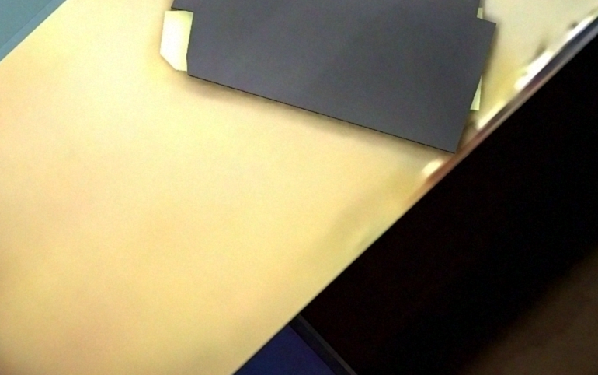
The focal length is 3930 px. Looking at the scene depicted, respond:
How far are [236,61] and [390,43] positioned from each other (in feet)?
0.475

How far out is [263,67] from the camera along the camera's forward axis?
12.050 ft

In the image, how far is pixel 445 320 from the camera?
424.7 cm

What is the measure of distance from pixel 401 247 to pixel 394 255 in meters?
0.012

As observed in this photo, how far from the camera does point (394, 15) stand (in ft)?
12.063

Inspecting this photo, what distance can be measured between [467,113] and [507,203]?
60.0cm

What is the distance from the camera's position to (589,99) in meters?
4.268

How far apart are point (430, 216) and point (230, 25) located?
64.3 centimetres

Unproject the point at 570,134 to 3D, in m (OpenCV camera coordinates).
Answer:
(0.295, -0.057, 4.264)

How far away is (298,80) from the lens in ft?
12.046

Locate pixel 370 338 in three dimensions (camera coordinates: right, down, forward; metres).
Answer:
(0.078, 0.162, 4.245)

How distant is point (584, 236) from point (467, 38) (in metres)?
0.629

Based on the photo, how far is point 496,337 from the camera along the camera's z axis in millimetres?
4245

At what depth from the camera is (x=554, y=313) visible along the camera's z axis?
167.20 inches

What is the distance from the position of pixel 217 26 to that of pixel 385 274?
647mm

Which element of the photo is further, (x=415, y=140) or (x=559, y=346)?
(x=559, y=346)

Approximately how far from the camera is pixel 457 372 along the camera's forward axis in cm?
424.2

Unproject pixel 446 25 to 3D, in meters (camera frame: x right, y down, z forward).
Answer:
(0.139, -0.152, 3.676)

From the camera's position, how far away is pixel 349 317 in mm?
4247

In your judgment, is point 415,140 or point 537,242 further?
point 537,242
